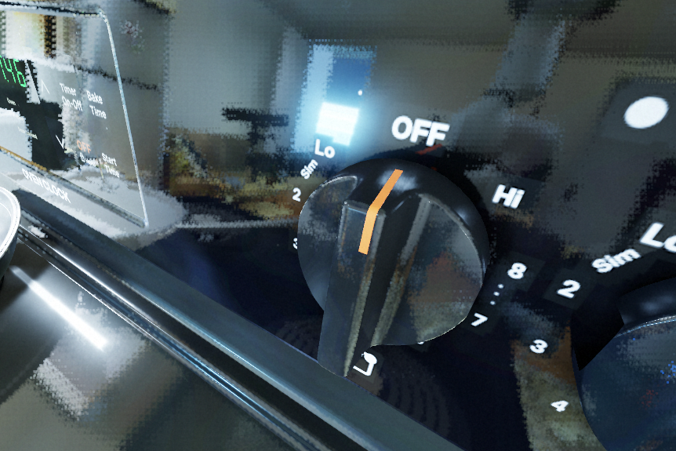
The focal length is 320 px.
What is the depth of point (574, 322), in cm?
7.3
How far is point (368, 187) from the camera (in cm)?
6.3
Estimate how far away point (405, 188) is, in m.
0.064
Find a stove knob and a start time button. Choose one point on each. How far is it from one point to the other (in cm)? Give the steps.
Stove knob: at (394, 216), depth ≈ 5.9 cm
Start time button: at (110, 157), depth ≈ 15.8 cm
Difference across the image ≈ 11.8 cm
Depth difference = 15.8 - 5.9 = 9.9 cm
Distance = √(difference across the image² + depth difference²) = √(11.8² + 9.9²) = 15.4 cm
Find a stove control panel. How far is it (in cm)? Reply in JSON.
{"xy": [5, 34], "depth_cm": 16.5}
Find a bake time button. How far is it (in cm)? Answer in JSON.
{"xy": [101, 107], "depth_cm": 14.5}
